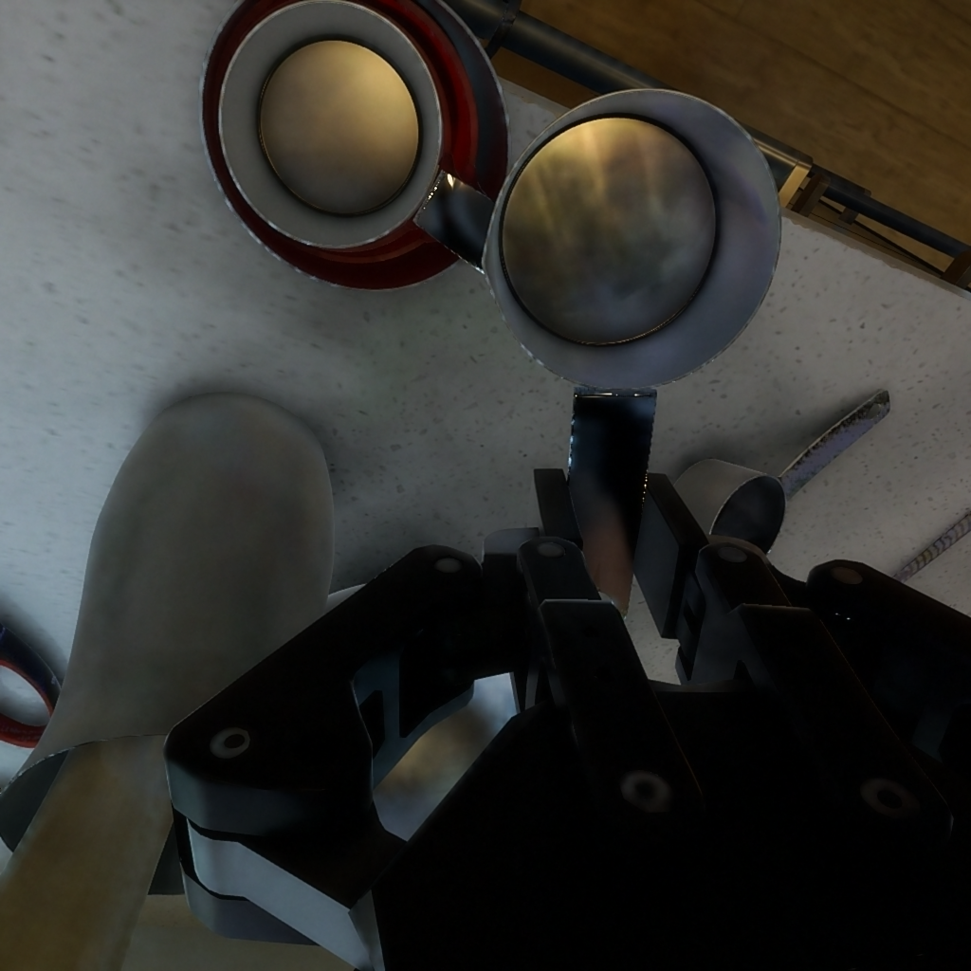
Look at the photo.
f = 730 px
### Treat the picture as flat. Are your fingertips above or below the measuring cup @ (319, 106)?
In the picture, the fingertips are below the measuring cup @ (319, 106).

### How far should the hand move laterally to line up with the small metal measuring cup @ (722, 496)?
Should be 3 inches to the right.

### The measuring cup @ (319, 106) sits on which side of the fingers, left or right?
Left, judging by the image.

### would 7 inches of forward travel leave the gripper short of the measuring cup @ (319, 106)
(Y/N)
N

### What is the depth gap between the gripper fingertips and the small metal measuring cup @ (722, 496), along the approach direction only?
The small metal measuring cup @ (722, 496): 5 inches.

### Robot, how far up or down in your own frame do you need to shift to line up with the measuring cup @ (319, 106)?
I'd say 4 inches up.

